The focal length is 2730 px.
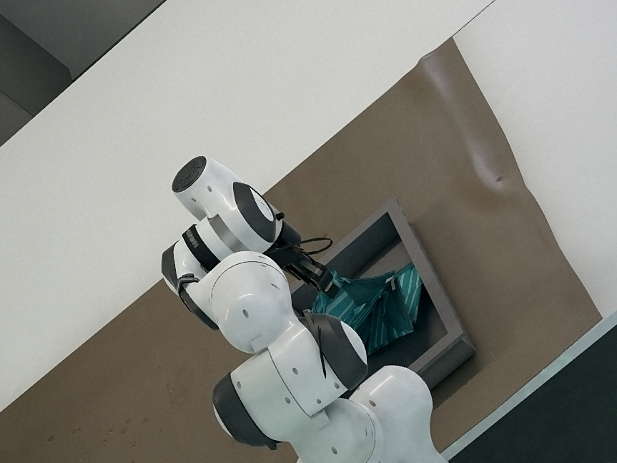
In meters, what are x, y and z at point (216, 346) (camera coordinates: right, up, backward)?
(-0.157, -0.198, -4.703)

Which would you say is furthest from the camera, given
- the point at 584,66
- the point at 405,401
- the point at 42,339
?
the point at 42,339

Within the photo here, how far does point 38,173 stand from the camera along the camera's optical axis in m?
5.362

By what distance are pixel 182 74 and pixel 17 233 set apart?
450 millimetres

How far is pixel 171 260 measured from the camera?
3.996 metres

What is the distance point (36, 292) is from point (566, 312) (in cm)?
132.3

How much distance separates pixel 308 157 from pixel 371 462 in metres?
1.105

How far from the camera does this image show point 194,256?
3981mm

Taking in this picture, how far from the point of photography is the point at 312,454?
3.691 m

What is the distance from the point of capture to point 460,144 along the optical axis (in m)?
4.558

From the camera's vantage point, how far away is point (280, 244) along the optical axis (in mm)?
4130

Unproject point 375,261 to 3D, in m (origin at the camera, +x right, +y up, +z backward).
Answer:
(0.112, -0.050, -4.539)

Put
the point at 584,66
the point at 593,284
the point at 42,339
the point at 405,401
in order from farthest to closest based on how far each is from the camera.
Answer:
the point at 42,339, the point at 584,66, the point at 593,284, the point at 405,401

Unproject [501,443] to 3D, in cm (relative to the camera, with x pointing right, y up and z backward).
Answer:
(37.0, -40.6, -523.7)

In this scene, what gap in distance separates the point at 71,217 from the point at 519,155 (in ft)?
3.608

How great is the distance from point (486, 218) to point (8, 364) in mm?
1106

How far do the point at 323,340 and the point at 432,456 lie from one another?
0.437 m

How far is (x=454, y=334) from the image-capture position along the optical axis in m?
4.232

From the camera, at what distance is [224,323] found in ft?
12.096

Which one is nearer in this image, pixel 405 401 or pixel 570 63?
pixel 405 401

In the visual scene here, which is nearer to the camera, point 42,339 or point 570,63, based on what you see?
point 570,63

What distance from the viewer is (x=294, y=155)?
4849mm

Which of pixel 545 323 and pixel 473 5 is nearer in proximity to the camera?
pixel 545 323
